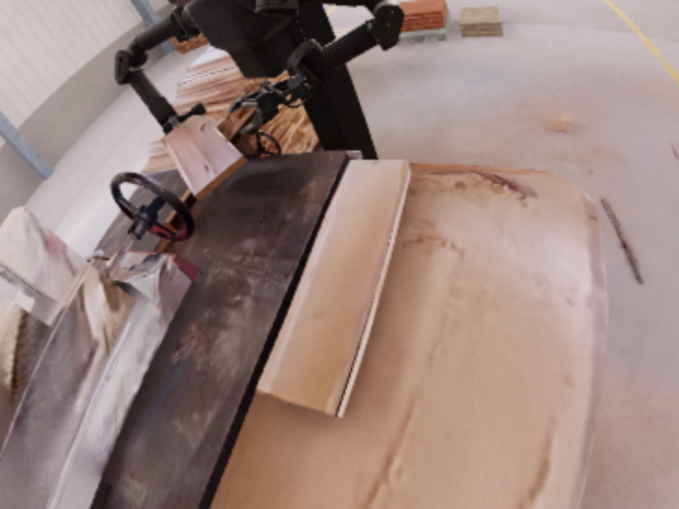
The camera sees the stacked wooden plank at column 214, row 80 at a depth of 1694 mm.
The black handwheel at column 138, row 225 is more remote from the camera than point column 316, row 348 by 133 mm.
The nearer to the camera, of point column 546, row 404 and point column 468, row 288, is point column 546, row 404.
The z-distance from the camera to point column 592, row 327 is 484 mm.
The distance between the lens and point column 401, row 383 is 540 mm.
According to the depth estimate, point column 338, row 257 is 648 mm from the camera.
